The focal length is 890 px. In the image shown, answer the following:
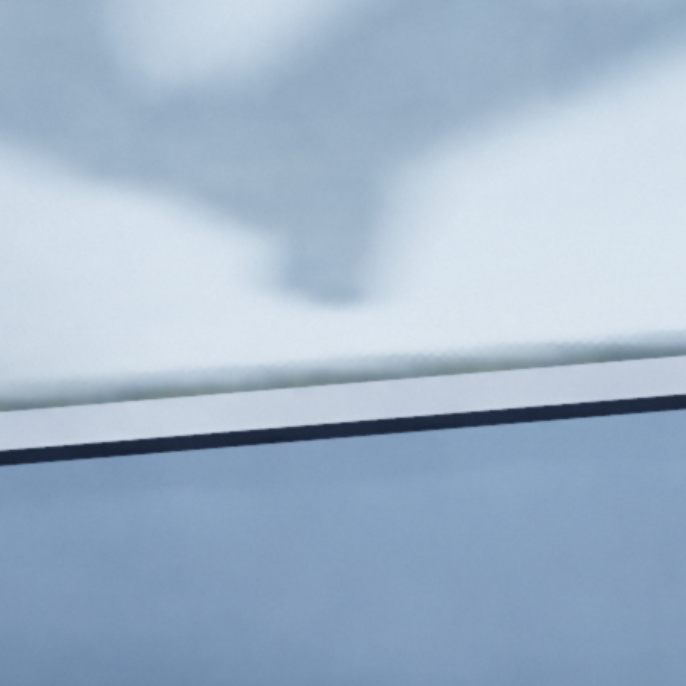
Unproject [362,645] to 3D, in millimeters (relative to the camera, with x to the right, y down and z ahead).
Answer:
(3, 52, 147)

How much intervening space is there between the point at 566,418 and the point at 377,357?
36mm

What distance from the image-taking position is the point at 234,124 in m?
0.079

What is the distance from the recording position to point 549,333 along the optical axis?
147 millimetres

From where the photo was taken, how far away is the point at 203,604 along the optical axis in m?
0.151

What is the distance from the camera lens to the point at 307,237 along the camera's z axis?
103 mm

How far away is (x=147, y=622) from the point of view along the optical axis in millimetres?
151

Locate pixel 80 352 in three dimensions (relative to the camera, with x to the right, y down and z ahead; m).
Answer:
(-0.040, 0.002, 0.139)

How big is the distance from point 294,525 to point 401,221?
2.81 inches

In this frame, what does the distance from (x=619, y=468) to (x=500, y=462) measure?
21mm

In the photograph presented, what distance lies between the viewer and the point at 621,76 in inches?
2.99

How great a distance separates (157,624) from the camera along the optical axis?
15.0 cm

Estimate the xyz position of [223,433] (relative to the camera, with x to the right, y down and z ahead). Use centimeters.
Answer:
(-2.1, 1.7, 16.0)

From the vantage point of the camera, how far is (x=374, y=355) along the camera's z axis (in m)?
0.153

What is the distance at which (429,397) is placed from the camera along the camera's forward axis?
6.22 inches
